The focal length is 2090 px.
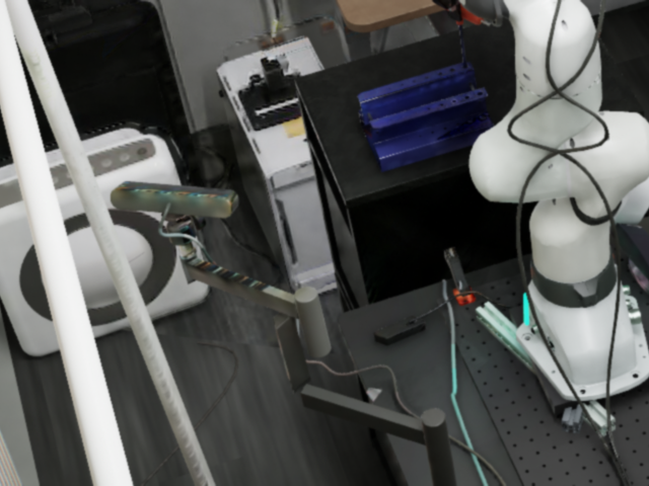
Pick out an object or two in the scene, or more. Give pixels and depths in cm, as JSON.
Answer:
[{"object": "blue tool holder", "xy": [420, 117], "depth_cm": 331.6}, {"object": "black hub", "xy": [398, 334], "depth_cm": 317.1}]

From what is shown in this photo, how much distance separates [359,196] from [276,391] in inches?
43.67

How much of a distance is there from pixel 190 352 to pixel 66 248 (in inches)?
94.85

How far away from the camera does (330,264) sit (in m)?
4.439

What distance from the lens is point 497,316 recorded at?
314.1cm

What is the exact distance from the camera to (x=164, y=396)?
11.397 ft

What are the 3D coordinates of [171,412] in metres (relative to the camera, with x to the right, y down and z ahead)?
(-0.255, 0.284, 3.504)

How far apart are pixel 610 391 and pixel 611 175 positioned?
345mm

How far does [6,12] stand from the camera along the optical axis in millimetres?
2322

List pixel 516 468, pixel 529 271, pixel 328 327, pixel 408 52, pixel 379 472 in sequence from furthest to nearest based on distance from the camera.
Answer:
pixel 328 327
pixel 379 472
pixel 408 52
pixel 529 271
pixel 516 468

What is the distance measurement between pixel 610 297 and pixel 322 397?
47.9cm

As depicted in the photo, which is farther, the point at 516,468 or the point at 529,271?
the point at 529,271

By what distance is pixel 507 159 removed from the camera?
2.801m

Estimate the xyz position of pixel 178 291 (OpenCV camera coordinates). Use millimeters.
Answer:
(-310, 103, 4464)

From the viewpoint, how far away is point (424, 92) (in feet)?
10.968

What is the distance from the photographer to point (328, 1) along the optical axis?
4746 millimetres

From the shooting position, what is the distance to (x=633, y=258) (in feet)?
10.232

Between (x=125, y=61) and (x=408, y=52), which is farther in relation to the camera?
(x=125, y=61)
